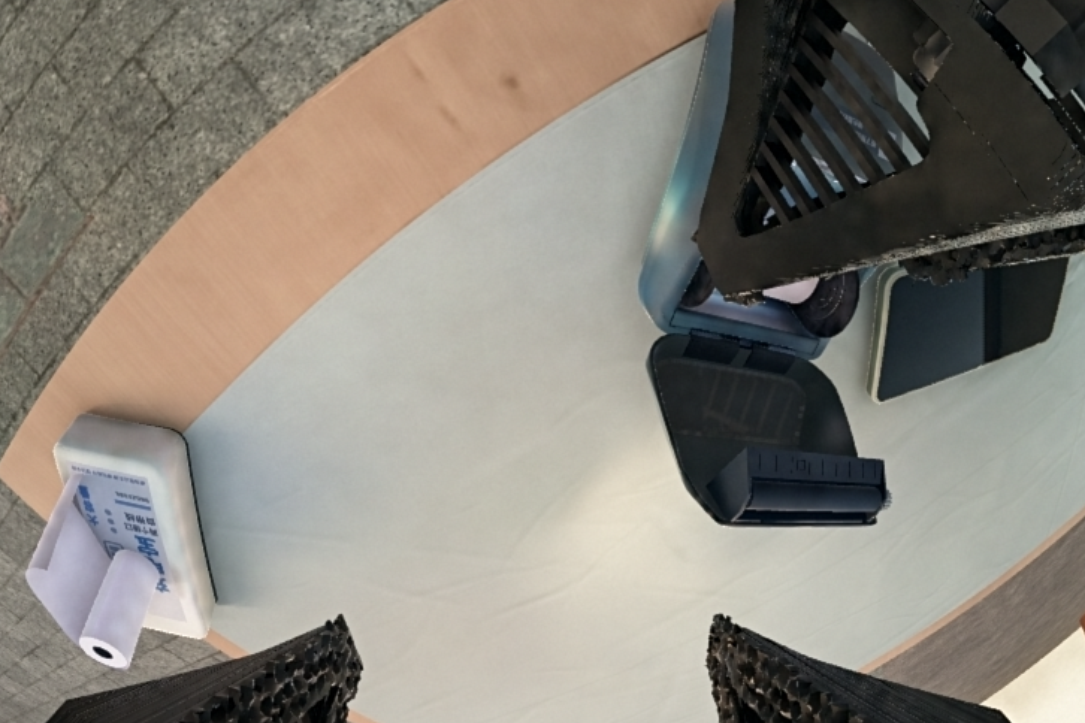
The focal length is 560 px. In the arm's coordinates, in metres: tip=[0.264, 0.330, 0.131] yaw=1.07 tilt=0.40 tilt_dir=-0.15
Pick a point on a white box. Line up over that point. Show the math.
White box: at (120, 481)
Spot straight below the gripper: (490, 360)
Gap right in the picture ≈ -0.178 m
Gap up in the picture ≈ -0.028 m
Picture right, in the arm's axes = (cos(yaw), sin(yaw)) = (cos(1.07), sin(1.07)) = (0.480, 0.877)
Picture up, in the arm's axes = (-sin(yaw), cos(yaw)) = (-0.877, 0.480)
Move = gap right · picture right + gap up · picture up = -0.178 · (0.480, 0.877) + (-0.028) · (-0.877, 0.480) = (-0.061, -0.170) m
Goal = tip + move = (0.264, 0.330) + (-0.061, -0.170) = (0.203, 0.160) m
Length of the move = √((-0.061)² + (-0.170)²) = 0.181 m
Lined up to begin with (within 0.02 m)? 0.181 ≥ 0.02, so no
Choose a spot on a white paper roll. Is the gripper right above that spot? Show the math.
White paper roll: at (108, 587)
Spot straight below the gripper: (490, 360)
Gap right in the picture ≈ -0.201 m
Gap up in the picture ≈ -0.074 m
Picture right, in the arm's axes = (cos(yaw), sin(yaw)) = (cos(1.07), sin(1.07)) = (0.480, 0.877)
Picture up, in the arm's axes = (-sin(yaw), cos(yaw)) = (-0.877, 0.480)
Move = gap right · picture right + gap up · picture up = -0.201 · (0.480, 0.877) + (-0.074) · (-0.877, 0.480) = (-0.032, -0.212) m
Goal = tip + move = (0.264, 0.330) + (-0.032, -0.212) = (0.232, 0.118) m
Length of the move = √((-0.032)² + (-0.212)²) = 0.214 m
Lined up (within 0.02 m)? 0.214 ≥ 0.02, so no
